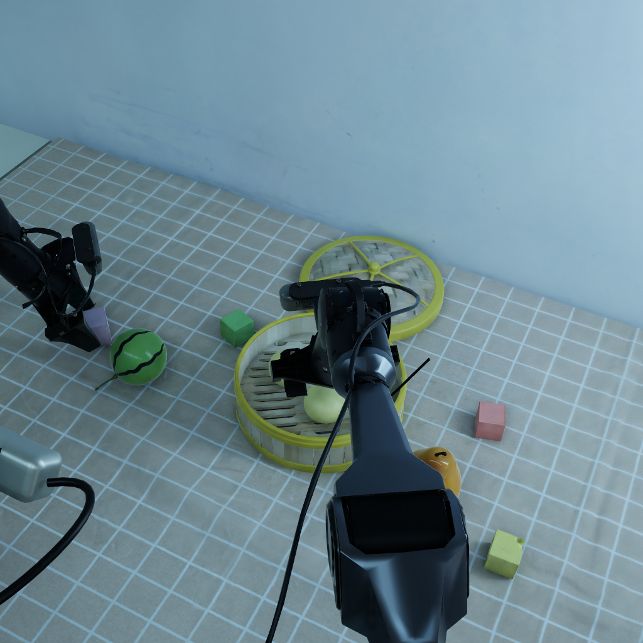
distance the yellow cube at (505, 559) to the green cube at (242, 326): 472 mm
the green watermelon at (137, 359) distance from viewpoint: 1068 mm
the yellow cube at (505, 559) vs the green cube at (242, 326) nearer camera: the yellow cube
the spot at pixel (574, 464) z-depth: 1045 mm
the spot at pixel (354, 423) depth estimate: 659 mm
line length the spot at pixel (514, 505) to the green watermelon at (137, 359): 506 mm
